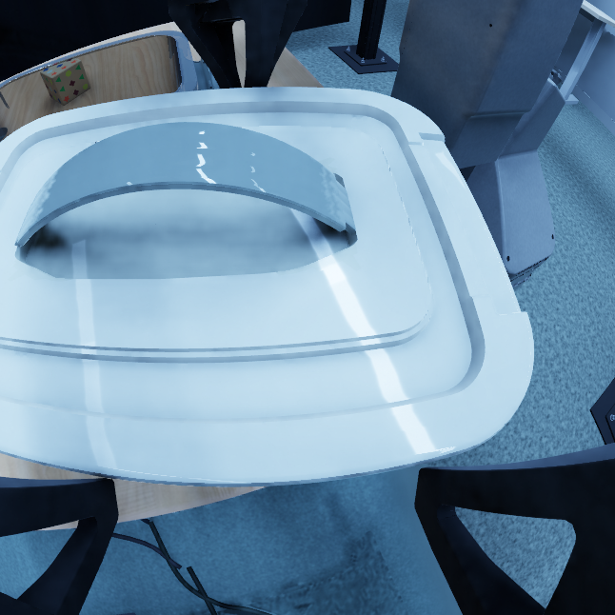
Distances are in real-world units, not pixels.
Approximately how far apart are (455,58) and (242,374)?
47.4 cm

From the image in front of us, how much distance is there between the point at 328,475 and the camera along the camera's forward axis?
81 millimetres

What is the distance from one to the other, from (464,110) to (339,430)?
1.515ft

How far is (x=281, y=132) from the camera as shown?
0.133m

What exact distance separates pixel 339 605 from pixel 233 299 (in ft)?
3.034

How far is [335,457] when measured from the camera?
0.271 ft

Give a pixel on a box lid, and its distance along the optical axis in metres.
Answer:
(130,229), 0.112 metres

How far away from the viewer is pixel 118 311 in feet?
0.304

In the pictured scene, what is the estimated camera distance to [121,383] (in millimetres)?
89

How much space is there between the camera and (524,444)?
844 millimetres

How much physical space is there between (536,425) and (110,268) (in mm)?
1136

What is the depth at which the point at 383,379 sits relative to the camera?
98 mm

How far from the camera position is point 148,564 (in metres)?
0.636

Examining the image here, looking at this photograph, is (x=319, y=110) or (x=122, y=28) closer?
(x=319, y=110)

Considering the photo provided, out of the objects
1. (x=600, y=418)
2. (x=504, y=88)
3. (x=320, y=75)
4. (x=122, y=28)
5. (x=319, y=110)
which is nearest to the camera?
(x=319, y=110)

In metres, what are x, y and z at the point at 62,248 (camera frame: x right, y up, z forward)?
(-0.089, 0.019, 0.105)

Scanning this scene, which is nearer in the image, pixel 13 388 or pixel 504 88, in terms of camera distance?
pixel 13 388

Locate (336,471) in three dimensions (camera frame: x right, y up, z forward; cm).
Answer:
(0.8, -4.1, 8.1)
